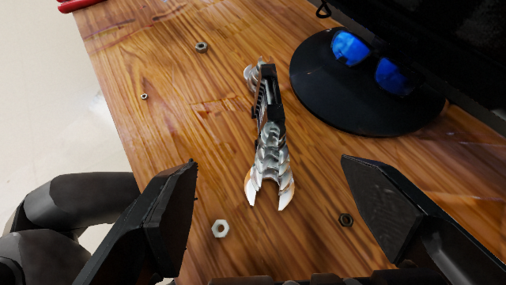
Fingertips: closer than 21 in to pixel (x=118, y=199)?
Answer: yep
Which sits nearest the claw tips: pixel (x=100, y=216) or pixel (x=489, y=74)?
Answer: pixel (x=489, y=74)
